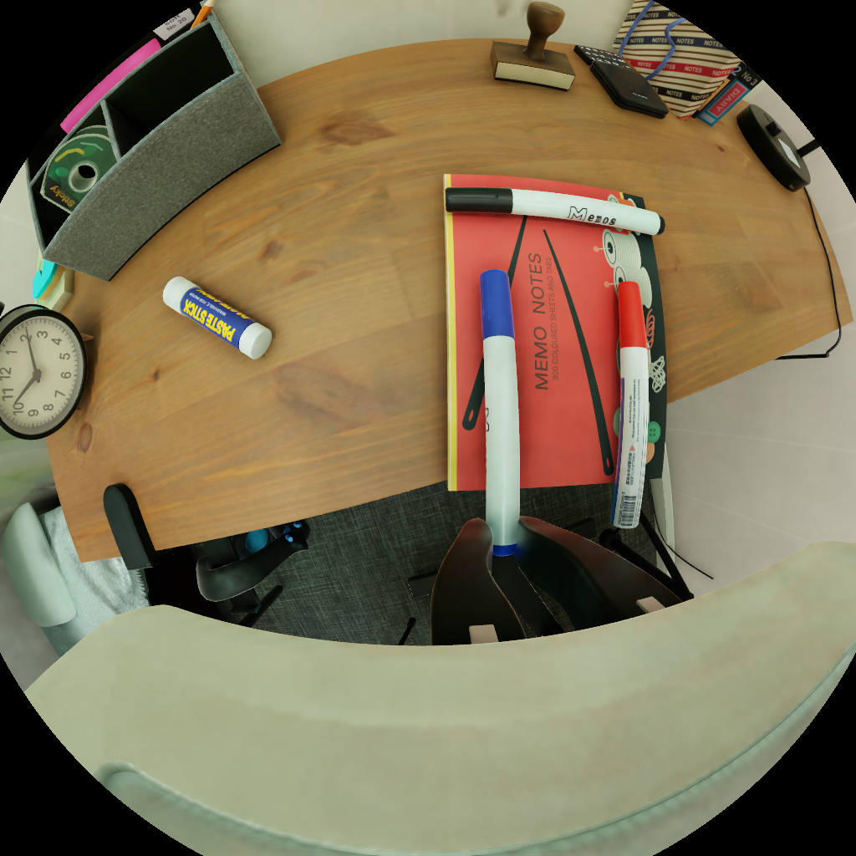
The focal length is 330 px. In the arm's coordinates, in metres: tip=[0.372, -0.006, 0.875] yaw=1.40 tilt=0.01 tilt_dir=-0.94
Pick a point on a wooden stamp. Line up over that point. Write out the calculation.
Wooden stamp: at (560, 73)
Going straight down, the gripper lands at: (440, 427)
Gap right in the image ≈ 0.072 m
Gap up in the image ≈ 0.319 m
Image right, in the arm's axes = (cos(yaw), sin(yaw)) = (cos(1.40), sin(1.40)) = (0.170, 0.985)
Image up, in the arm's axes = (-sin(yaw), cos(yaw)) = (-0.985, 0.170)
Move = gap right × image right + gap up × image up = 0.072 × (0.170, 0.985) + 0.319 × (-0.985, 0.170) = (-0.302, 0.125) m
Goal = tip + move = (0.372, -0.006) + (-0.302, 0.125) = (0.070, 0.119) m
Distance to move = √((-0.302)² + 0.125²) = 0.327 m
Lined up to begin with (within 0.02 m)? 0.327 ≥ 0.02, so no
